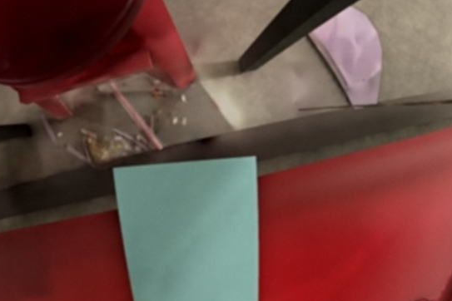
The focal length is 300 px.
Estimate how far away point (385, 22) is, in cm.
78.5
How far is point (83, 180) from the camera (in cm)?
86.4
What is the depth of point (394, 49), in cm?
80.1
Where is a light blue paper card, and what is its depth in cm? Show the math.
Position in the image: (189, 224)
Edge pixels: (125, 248), (257, 237)
Size in the image = sqrt((257 - 125)^2 + (248 - 237)^2) = 132 px
Real size ≈ 6.3 cm
Depth = focal length * real size / size in the image = 300 * 6.3 / 132 = 14.3 cm
